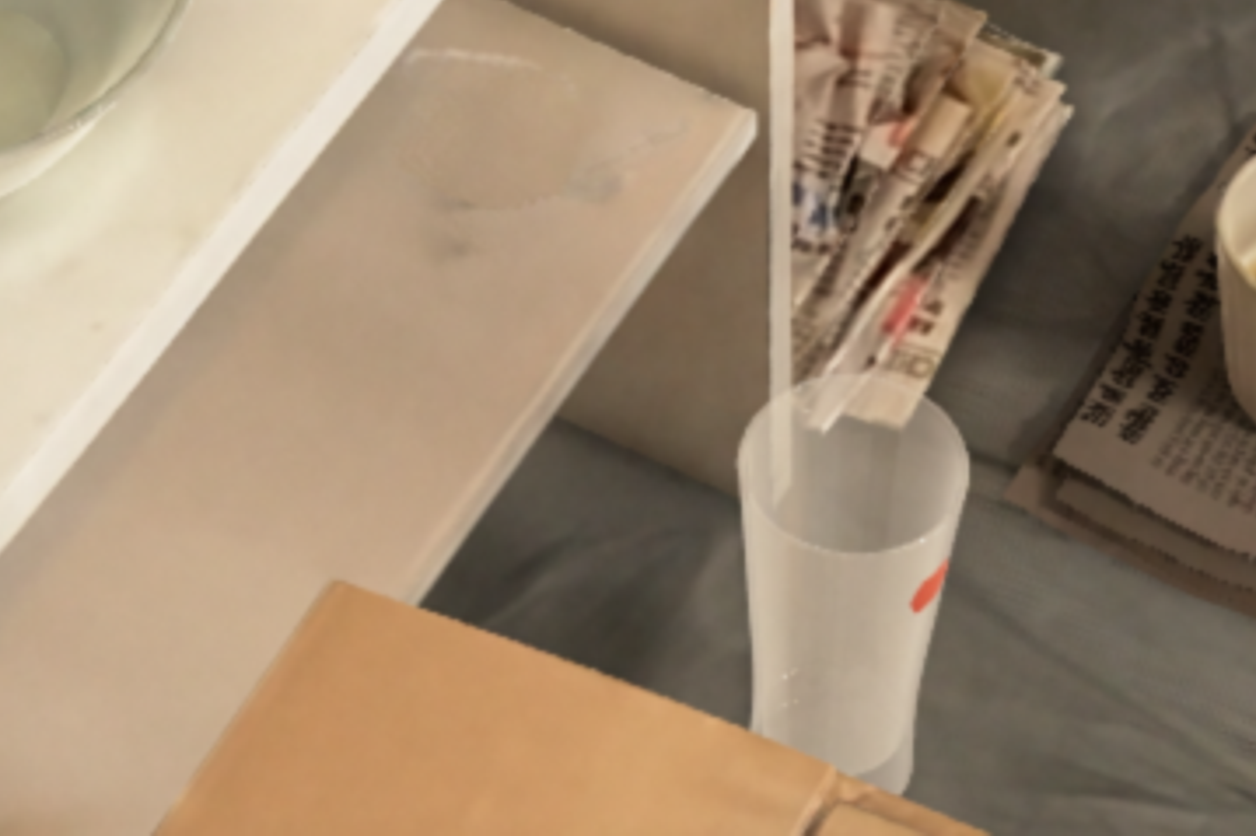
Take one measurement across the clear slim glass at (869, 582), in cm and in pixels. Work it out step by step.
Real size ≈ 5.4 cm
Edges: (745, 558), (940, 596)
Apparent size = √((940 - 745)² + (596 - 558)²) = 199 px
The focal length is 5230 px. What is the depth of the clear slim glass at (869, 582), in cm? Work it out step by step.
Depth = focal length · real size / apparent size = 5230 · 5.4 / 199 = 141.9 cm
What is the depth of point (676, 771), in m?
1.088
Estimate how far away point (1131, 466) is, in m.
1.563
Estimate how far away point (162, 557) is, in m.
1.320
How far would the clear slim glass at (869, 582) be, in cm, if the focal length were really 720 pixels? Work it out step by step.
Depth = focal length · real size / apparent size = 720 · 5.4 / 199 = 19.5 cm
